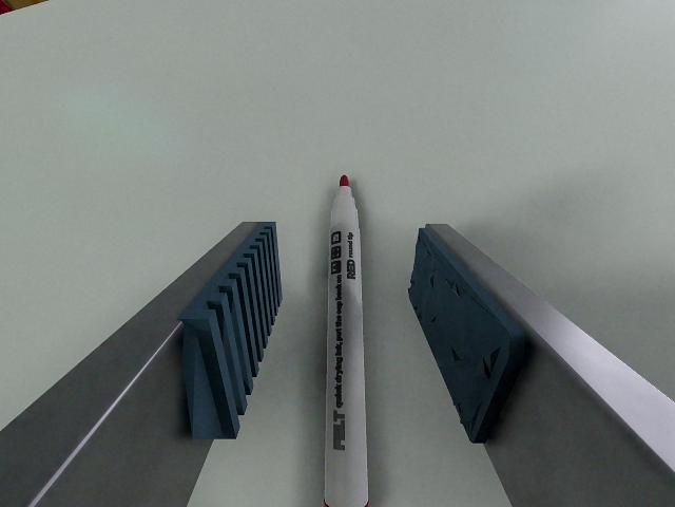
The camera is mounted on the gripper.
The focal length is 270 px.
gripper-frame up/down to the white marker (mm; use signs: + is up): -22
fingertip plane to the white marker (mm): 9
the spot at pixel (484,63) fingertip range (mm): 157
lateral correction for the spot at pixel (407,222): right
the spot at pixel (239,35) approach-axis distance ahead of gripper (mm): 130
